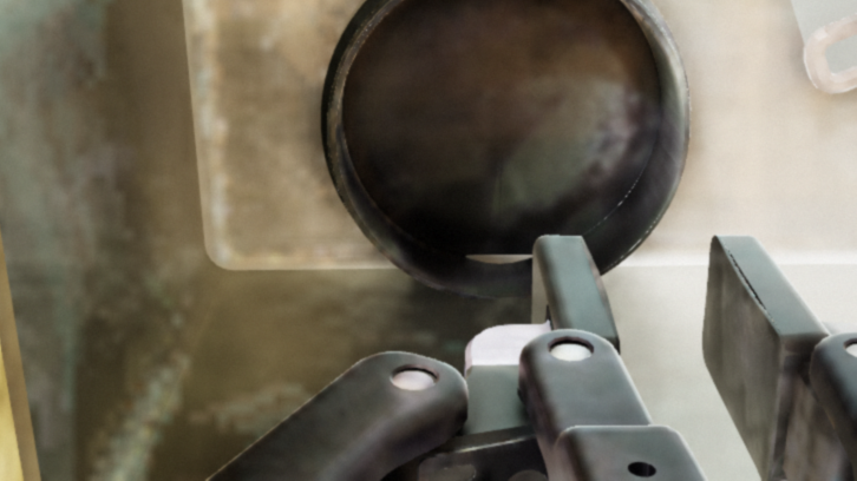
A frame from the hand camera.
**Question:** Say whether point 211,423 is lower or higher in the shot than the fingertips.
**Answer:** In the shot, point 211,423 appears lower than the fingertips.

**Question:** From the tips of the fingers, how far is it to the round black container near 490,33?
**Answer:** 12.7 centimeters away.

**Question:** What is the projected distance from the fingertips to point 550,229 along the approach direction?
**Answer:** 12.5 centimeters along the approach axis.

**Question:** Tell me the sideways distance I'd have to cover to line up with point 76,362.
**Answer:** Looks like 9.7 centimeters to the left.

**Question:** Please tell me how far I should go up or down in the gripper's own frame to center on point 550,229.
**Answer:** The gripper should go 3.9 centimeters down.

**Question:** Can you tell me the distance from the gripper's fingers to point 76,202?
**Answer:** Close to 10.0 centimeters.

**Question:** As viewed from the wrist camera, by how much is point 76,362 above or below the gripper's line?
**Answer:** Move 2.0 centimeters down.

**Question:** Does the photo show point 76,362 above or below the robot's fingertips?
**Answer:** In the photo, point 76,362 is below the robot's fingertips.

